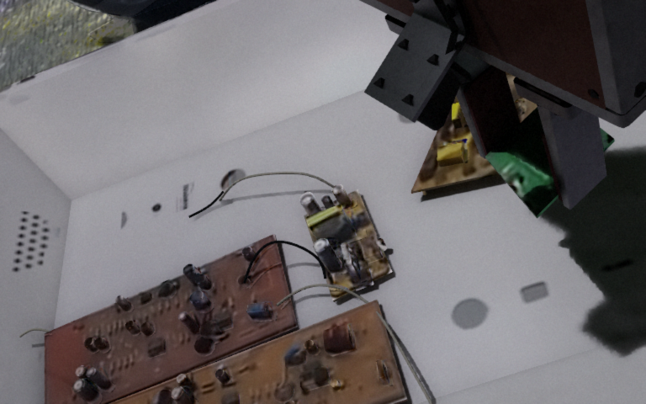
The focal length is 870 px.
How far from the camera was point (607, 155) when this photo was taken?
1.496 feet

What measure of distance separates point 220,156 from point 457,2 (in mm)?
312

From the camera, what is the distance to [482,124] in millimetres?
376

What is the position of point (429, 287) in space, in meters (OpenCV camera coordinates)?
(0.054, 0.044, 0.446)

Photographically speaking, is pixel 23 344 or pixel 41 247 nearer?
pixel 23 344

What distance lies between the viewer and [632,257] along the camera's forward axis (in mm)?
413

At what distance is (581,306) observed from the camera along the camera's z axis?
1.333 feet

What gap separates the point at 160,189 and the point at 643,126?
11.88 inches

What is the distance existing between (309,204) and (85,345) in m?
0.15

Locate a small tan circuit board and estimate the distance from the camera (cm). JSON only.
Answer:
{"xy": [344, 267], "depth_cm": 46.9}

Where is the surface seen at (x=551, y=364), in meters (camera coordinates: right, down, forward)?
(0.103, 0.073, 0.393)

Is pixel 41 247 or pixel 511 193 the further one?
pixel 41 247

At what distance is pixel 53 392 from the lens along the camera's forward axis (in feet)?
1.60

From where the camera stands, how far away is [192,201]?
55.6 centimetres

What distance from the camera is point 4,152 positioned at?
61.7 centimetres

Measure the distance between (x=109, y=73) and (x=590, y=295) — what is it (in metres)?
0.37

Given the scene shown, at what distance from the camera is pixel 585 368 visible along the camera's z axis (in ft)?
1.25

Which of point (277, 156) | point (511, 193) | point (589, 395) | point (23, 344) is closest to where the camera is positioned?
point (589, 395)
